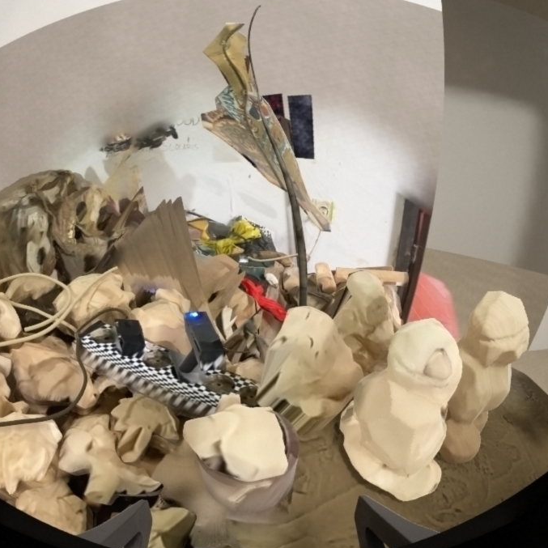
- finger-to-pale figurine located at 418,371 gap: 15.4 centimeters.
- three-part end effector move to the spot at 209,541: Left: 4.9 centimeters; down: 19.3 centimeters; forward: 13.6 centimeters.
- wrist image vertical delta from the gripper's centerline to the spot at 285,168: Up: 19.9 centimeters.
